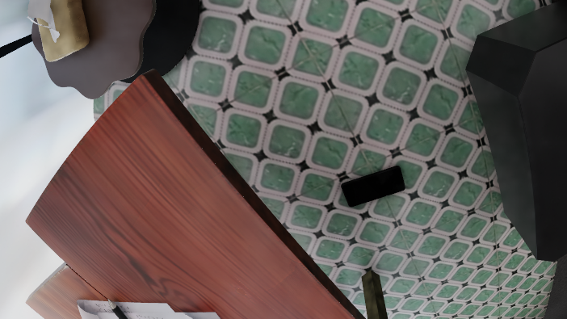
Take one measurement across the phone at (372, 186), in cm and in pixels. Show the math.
Physical size: about 16.2 cm
Endpoints: (344, 195), (402, 177)
Size in the image = sqrt((402 - 344)^2 + (195 - 177)^2) = 61 px
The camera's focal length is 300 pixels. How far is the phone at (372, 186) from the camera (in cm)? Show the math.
Distance = focal length * physical size / size in the image = 300 * 16.2 / 61 = 79.7 cm
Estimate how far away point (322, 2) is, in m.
0.53
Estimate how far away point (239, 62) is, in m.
0.60
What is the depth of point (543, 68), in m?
0.37
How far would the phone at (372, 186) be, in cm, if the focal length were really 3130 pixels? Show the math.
Distance = focal length * physical size / size in the image = 3130 * 16.2 / 61 = 831.2 cm
